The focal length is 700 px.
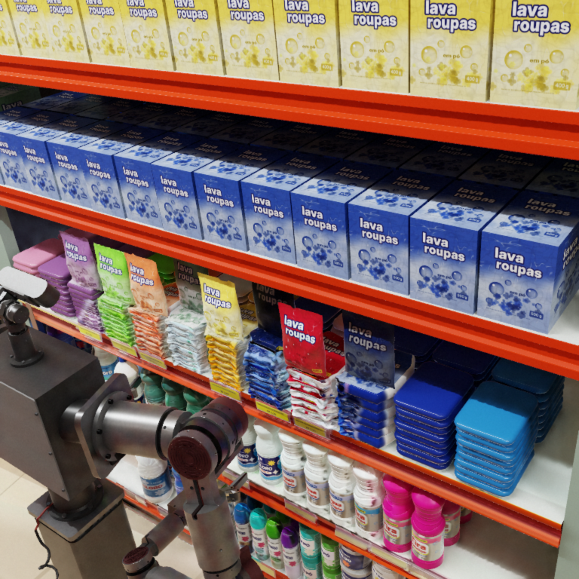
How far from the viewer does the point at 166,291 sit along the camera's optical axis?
6.604 ft

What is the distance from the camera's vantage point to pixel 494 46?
102.6cm

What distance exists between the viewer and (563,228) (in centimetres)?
116.5

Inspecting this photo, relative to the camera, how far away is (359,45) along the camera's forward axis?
116.0 cm

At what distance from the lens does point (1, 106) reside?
231.6cm

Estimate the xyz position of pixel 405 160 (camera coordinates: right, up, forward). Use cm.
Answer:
(25.0, 27.7, 149.6)

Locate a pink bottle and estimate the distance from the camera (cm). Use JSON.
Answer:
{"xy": [422, 554], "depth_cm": 167.5}

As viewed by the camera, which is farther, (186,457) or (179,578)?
(179,578)

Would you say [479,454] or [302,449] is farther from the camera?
[302,449]

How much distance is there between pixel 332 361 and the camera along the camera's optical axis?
1.645 meters

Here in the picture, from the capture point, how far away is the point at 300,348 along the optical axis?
1573mm

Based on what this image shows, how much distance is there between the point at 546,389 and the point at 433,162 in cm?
54.2

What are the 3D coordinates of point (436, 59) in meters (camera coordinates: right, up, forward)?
(0.230, 0.358, 1.086)

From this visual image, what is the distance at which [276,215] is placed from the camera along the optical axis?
145.9cm

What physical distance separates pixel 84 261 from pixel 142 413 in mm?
797

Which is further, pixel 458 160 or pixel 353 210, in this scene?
pixel 458 160

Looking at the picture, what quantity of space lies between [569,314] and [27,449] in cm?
112.3

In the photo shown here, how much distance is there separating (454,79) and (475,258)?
307 millimetres

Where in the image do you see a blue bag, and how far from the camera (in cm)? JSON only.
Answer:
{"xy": [365, 424], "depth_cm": 157.5}
